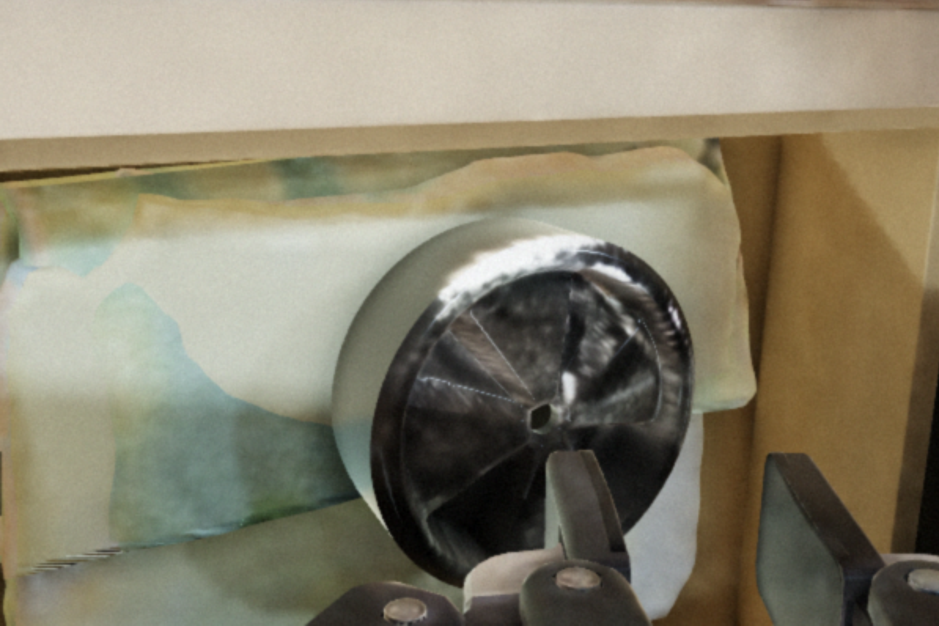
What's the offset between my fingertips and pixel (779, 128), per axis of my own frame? Right: 39 mm, up: 47 mm, forward: 93 mm.
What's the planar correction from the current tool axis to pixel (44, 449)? Left: 113 mm, down: 12 mm.
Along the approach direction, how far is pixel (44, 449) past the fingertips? About 59 mm.
